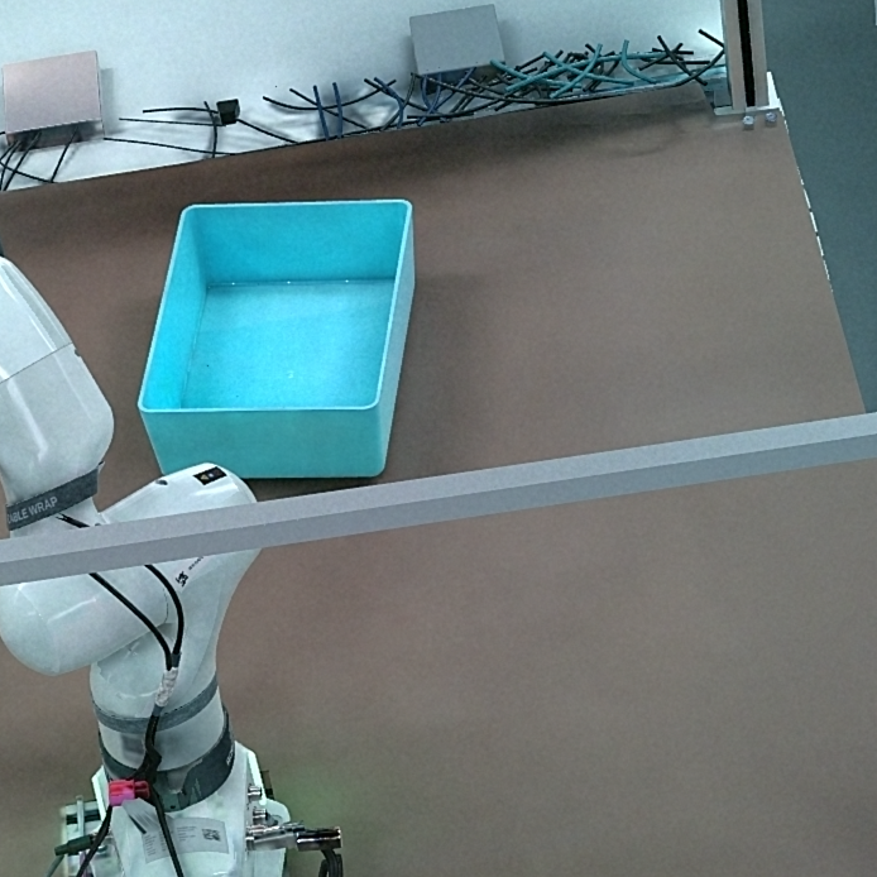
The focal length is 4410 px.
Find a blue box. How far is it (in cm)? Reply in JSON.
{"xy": [302, 297], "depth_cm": 458.9}
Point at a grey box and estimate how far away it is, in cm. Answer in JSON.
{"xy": [454, 44], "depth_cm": 486.0}
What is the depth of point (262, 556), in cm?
430.9
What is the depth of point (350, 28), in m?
4.955
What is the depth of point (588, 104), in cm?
475.9
